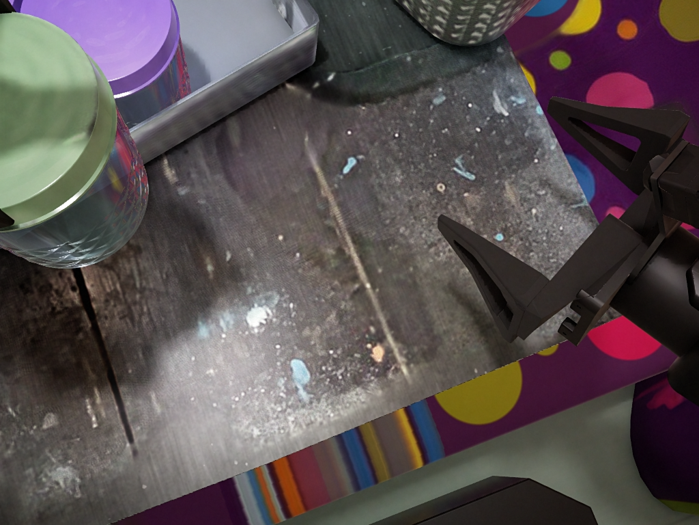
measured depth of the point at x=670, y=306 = 39.8 cm
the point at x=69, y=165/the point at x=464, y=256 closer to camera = the point at x=69, y=165
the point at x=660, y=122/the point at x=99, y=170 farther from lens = the point at x=660, y=122
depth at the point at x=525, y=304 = 39.2 cm
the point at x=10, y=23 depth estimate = 33.7 cm
